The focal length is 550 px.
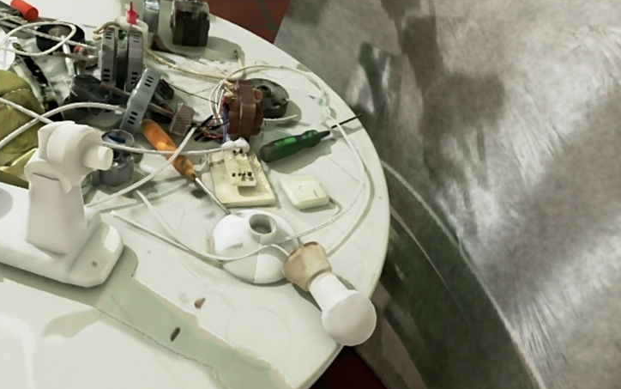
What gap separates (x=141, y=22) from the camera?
921 millimetres

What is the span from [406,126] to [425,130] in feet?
0.137

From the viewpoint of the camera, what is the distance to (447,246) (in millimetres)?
1097

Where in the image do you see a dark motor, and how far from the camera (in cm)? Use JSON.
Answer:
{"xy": [191, 11], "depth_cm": 95.3}

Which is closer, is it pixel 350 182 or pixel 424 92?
pixel 350 182

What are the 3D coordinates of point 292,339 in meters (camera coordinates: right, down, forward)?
(-0.021, 0.161, 0.625)

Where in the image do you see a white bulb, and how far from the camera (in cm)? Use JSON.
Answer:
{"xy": [350, 329], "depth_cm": 59.7}

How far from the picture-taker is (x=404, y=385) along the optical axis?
1.341 meters

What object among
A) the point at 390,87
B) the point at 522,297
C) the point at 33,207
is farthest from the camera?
the point at 390,87

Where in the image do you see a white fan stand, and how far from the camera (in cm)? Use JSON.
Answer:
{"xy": [54, 174], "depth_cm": 52.3}

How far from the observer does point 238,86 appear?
0.816 meters

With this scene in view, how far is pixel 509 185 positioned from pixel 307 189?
39.2cm

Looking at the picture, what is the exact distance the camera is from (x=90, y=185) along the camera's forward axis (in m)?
0.713

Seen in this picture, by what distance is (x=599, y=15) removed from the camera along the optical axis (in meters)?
0.794

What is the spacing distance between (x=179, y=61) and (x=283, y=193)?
0.349m

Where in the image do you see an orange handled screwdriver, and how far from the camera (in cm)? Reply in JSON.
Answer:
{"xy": [153, 132], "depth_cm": 78.0}

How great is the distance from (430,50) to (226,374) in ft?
2.271

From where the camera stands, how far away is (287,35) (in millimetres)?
1267

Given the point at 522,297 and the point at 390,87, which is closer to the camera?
the point at 522,297

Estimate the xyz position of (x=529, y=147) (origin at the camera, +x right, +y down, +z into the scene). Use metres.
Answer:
(0.360, -0.078, 0.923)

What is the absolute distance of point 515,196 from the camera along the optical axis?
964 mm
